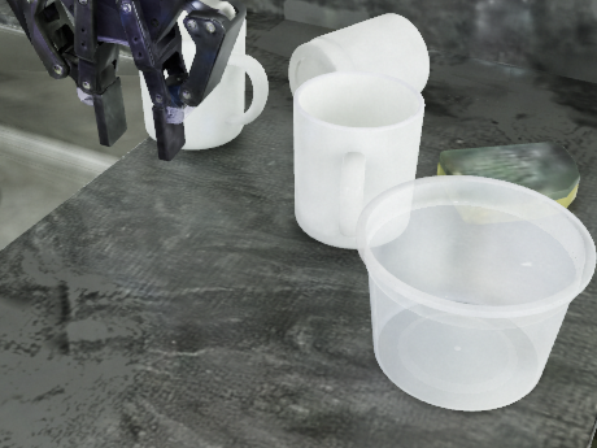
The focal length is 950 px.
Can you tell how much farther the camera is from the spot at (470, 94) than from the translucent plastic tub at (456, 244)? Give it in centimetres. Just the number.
23.7
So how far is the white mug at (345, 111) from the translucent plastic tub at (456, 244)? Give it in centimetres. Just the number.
13.0
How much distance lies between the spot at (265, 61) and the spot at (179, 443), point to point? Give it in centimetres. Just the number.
43.9
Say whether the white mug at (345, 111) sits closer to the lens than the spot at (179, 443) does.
no
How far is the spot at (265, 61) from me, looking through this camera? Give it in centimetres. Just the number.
82.3
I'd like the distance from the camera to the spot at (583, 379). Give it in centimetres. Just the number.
50.5
